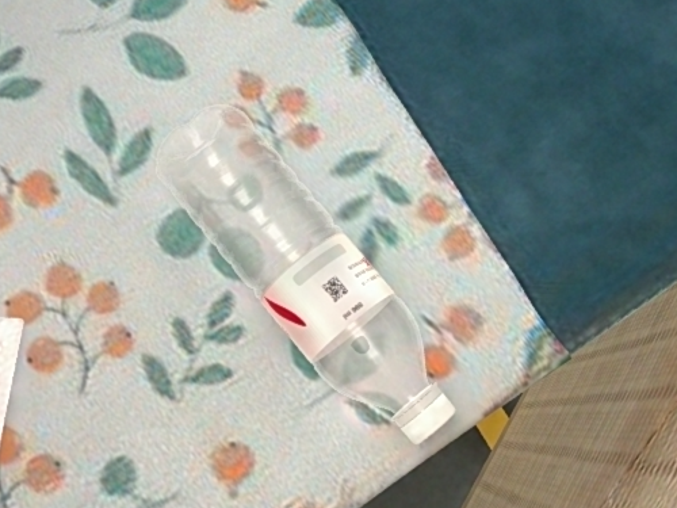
Which is closer to where the photo was taken from, the clear plastic water bottle seen at column 336, row 285 or pixel column 553, row 71?

The clear plastic water bottle seen at column 336, row 285

How far back from the lens is pixel column 446, row 337 (cm)?

Approximately 47.1 centimetres

please estimate depth for pixel column 114, row 35
Answer in cm.

Approximately 52.0 centimetres

How far is pixel column 563, row 35 from where the picture was taken (cm)?

Approximately 52.1 centimetres

please estimate depth for pixel column 501, row 224
Answer in cm.

Approximately 48.9 centimetres

how far between the clear plastic water bottle seen at column 336, row 285 and pixel column 114, row 35
Answer in cm.

Approximately 23.9 centimetres

Depth to pixel column 33, row 309, please. Answer in cm.

Approximately 47.8 centimetres

